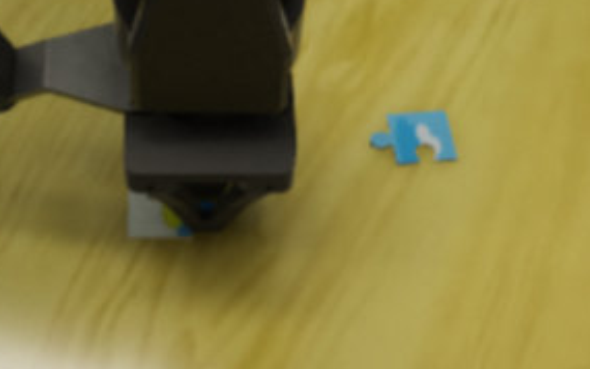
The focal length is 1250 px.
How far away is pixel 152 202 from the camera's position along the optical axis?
1.915 feet

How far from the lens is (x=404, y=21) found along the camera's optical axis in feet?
2.167

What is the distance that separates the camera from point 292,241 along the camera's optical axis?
0.578 metres

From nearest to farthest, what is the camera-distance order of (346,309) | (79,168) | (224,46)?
(224,46)
(346,309)
(79,168)

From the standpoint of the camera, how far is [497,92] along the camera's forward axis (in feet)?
2.085

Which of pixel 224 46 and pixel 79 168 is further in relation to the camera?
pixel 79 168

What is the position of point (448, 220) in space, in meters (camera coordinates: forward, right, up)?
(0.588, 0.072, -0.017)

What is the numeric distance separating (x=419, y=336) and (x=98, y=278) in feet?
0.481

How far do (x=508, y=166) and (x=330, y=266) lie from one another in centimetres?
10.6

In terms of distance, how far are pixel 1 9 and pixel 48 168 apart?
0.106 meters

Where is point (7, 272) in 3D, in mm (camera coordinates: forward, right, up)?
(561, -129, -40)

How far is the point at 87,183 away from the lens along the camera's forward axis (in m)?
0.591

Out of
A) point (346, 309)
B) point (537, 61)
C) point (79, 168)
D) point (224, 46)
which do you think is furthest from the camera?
point (537, 61)

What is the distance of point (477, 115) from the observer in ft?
2.055

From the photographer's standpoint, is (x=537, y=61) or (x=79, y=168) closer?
(x=79, y=168)

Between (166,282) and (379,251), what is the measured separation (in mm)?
99

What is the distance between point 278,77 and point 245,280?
5.64 inches

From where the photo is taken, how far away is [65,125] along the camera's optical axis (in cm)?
61.1

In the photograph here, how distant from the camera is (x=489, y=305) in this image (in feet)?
1.844

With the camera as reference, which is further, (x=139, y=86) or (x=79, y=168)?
(x=79, y=168)

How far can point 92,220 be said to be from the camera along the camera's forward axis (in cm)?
57.9

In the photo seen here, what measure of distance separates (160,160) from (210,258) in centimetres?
10.7

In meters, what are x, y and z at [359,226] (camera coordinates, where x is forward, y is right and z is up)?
(0.584, 0.030, -0.020)
